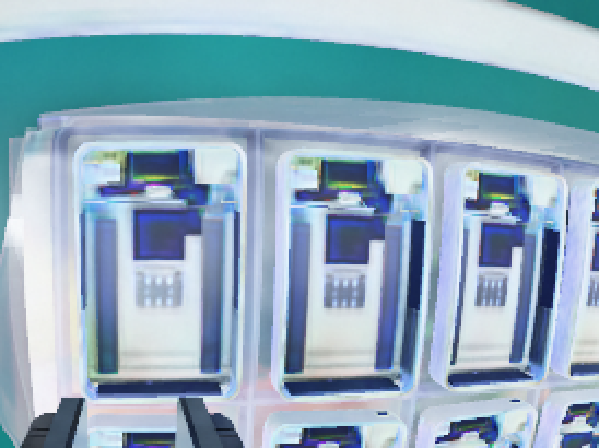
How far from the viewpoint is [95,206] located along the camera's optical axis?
8.61 inches

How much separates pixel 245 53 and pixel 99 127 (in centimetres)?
8.6

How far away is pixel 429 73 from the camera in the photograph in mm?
291

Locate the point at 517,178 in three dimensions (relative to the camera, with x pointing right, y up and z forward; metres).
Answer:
(0.114, 0.026, 0.276)

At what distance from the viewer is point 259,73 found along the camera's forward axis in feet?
0.870

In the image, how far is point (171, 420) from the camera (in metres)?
0.224

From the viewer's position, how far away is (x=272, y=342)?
0.247 metres

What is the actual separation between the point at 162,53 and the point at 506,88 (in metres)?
0.192

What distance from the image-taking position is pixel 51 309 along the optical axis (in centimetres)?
21.7

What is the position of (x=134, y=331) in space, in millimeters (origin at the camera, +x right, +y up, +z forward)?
(-70, -46, 226)

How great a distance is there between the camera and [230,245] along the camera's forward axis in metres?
0.236

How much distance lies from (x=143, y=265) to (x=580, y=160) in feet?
0.806

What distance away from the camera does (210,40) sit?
0.845ft

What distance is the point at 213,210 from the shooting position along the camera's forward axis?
0.233 meters

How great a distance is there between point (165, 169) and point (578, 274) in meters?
0.220

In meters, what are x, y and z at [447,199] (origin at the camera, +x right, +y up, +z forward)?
(0.071, 0.013, 0.261)
